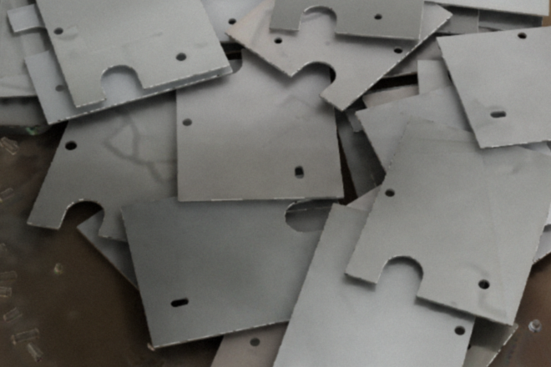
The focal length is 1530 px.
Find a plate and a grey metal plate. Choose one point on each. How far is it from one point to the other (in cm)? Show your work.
Plate: at (263, 263), depth ~ 52.6 cm
Grey metal plate: at (490, 232), depth ~ 53.3 cm
Gap in the image plane ~ 7.9 cm
Depth gap = 53.3 - 52.6 = 0.7 cm
Straight-line distance = sqrt(gap in the image plane**2 + depth gap**2) = sqrt(7.9**2 + 0.7**2) = 7.9 cm
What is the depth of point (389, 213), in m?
0.54
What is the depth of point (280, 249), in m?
0.53
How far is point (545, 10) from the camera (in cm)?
61.2
